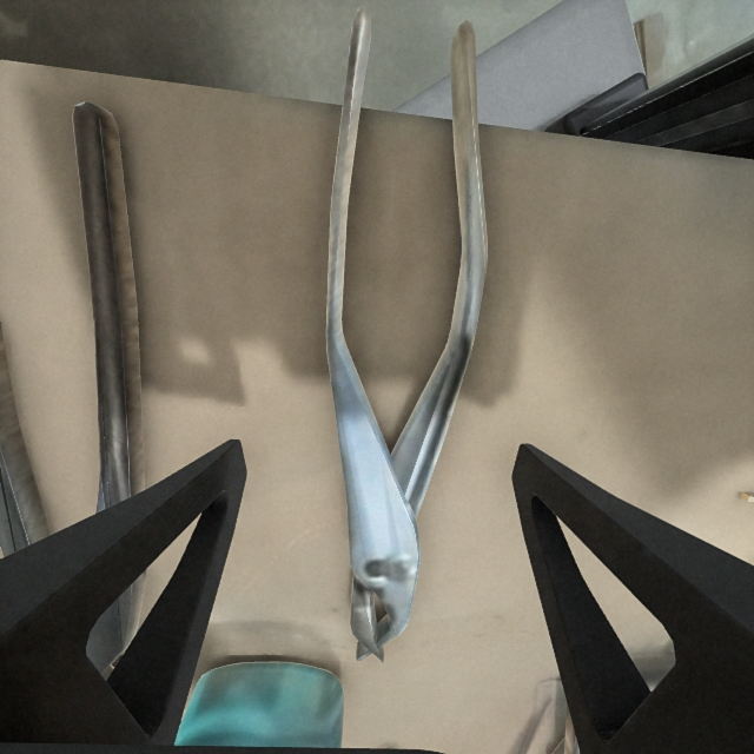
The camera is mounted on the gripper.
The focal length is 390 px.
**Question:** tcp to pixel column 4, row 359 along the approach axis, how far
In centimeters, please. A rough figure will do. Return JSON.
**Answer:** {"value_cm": 2}

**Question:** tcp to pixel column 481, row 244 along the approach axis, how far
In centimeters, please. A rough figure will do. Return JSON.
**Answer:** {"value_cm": 2}

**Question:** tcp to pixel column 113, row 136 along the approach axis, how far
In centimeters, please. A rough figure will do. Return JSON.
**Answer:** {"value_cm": 3}

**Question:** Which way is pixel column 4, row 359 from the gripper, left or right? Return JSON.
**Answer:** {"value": "left"}

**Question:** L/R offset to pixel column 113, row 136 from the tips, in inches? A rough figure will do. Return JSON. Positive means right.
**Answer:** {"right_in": -3}

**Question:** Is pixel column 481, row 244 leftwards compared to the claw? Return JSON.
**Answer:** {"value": false}

